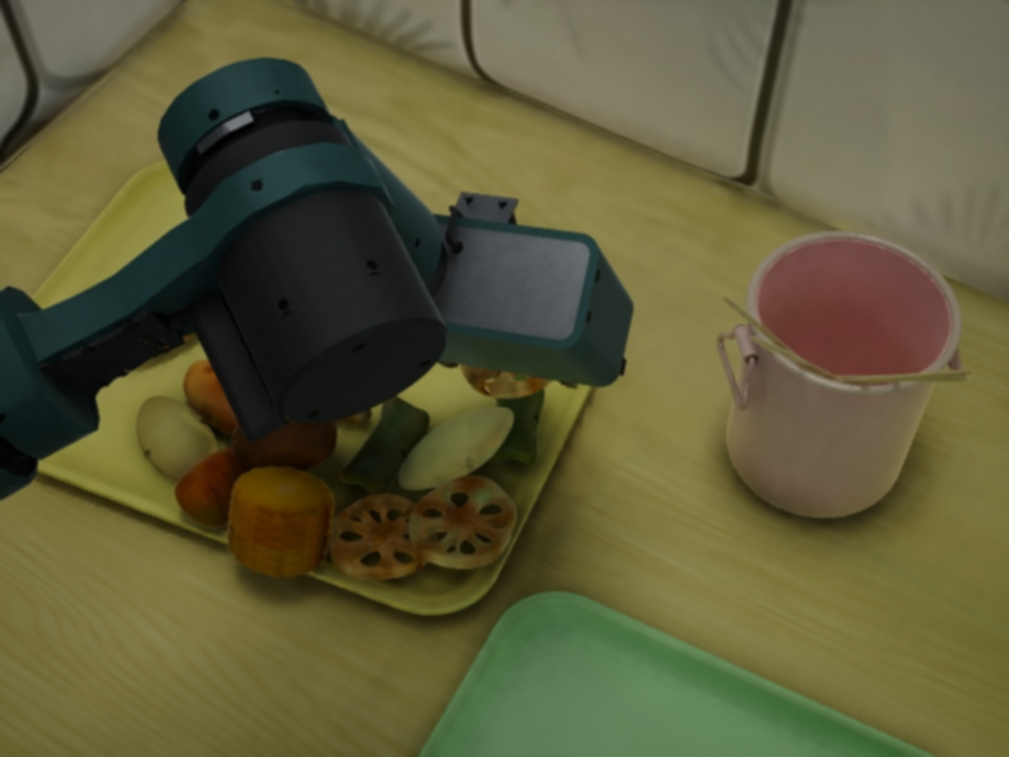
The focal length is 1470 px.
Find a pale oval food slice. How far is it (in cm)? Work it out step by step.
Pixel: (465, 455)
Endpoints: (399, 484), (512, 412)
Apparent size = √((512 − 399)² + (484 − 412)²) = 134 px
True size ≈ 6.8 cm
Depth = focal length × true size ÷ apparent size = 1470 × 6.8 ÷ 134 = 74.6 cm
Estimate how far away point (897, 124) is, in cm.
78.0
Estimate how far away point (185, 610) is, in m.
0.700
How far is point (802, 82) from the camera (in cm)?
79.3
